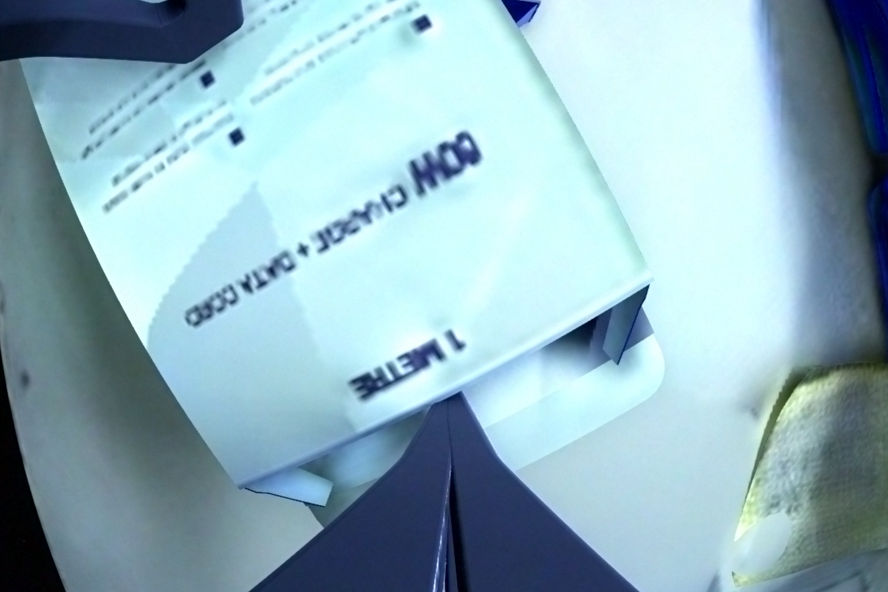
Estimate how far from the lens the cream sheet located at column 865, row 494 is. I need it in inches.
Measured from the camera, the cream sheet is 6.5 in away.
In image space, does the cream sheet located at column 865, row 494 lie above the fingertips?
No.
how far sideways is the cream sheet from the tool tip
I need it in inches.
Measured left/right from the fingertips, the cream sheet sits 8.3 in to the right.
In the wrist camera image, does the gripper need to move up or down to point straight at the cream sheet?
To be aimed dead at the cream sheet, I should move in my camera view down.
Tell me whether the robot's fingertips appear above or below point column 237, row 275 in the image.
The robot's fingertips appear below point column 237, row 275 in the image.
